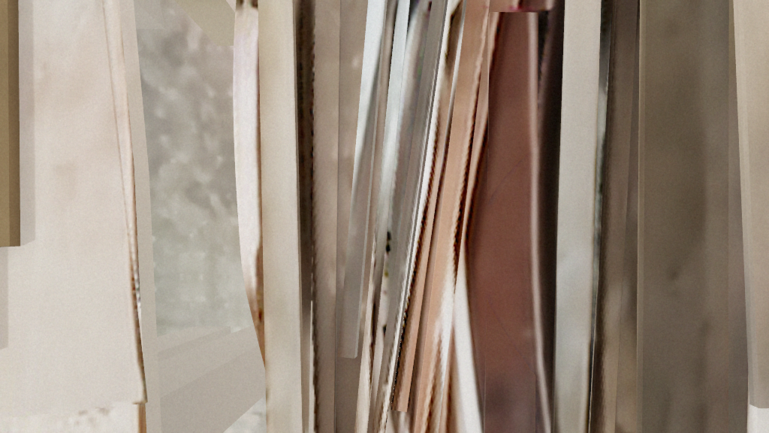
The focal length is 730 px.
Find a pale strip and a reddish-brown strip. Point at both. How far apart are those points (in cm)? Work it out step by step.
Pale strip: at (284, 180), depth ≈ 41.5 cm
Reddish-brown strip: at (520, 57), depth ≈ 42.5 cm
Offset in the image plane ≈ 15.4 cm
Depth offset = 42.5 - 41.5 = 1.0 cm
Total distance = sqrt(offset in the image plane^2 + depth offset^2) = sqrt(15.4^2 + 1.0^2) = 15.4 cm
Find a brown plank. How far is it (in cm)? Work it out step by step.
Position in the image: (694, 105)
Edges: (637, 216), (728, 216)
Size in pixels = 728 - 637 = 91 px
Physical size ≈ 4.4 cm
Depth = focal length * physical size / size in pixels = 730 * 4.4 / 91 = 35.3 cm
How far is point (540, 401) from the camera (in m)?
0.41
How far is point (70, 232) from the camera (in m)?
0.35
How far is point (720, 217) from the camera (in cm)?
36.9
